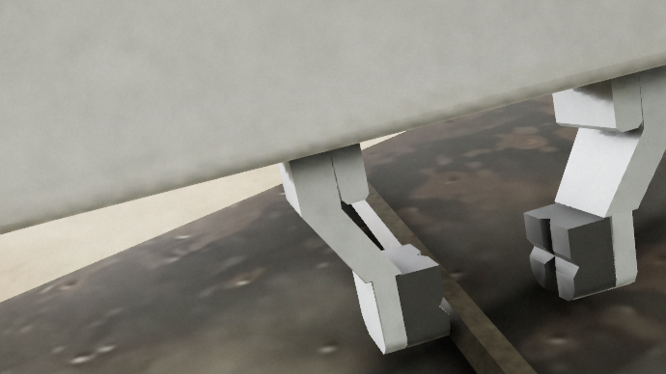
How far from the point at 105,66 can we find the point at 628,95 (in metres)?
0.098

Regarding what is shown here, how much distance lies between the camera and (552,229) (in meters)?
0.136

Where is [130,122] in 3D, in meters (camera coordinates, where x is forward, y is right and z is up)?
(0.099, -0.033, 0.010)

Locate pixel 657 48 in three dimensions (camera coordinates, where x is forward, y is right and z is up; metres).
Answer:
(0.118, 0.058, 0.025)

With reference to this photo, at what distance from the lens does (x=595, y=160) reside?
14.0 cm

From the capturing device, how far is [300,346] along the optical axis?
146 millimetres

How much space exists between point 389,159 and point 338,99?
141 millimetres

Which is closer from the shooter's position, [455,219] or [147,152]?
[147,152]

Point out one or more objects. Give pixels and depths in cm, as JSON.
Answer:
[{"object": "long hexagonal bar", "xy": [506, 369], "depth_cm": 11.6}]

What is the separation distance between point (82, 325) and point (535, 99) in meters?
0.212

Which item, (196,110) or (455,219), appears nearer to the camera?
(196,110)

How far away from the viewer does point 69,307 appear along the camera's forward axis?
0.579 ft

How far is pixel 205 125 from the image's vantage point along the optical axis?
0.101 metres

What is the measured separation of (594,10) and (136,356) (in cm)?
12.6

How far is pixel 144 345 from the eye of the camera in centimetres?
15.4

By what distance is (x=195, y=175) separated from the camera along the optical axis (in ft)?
0.341

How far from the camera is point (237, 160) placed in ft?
0.344
